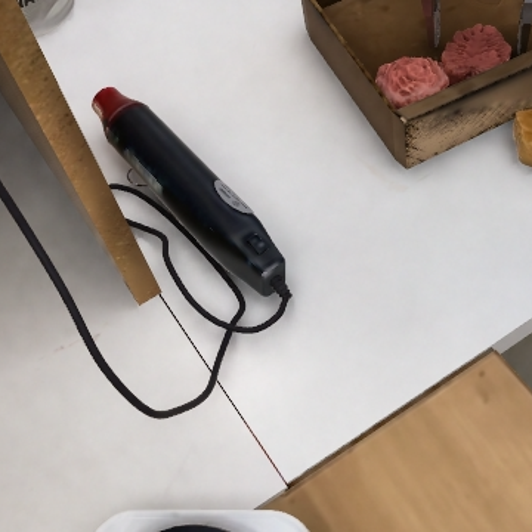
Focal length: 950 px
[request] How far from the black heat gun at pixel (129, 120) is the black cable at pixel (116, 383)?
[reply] About 0.303 m.
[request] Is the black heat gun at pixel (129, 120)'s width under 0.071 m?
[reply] Yes.
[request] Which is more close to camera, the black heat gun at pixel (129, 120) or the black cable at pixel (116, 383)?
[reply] The black cable.
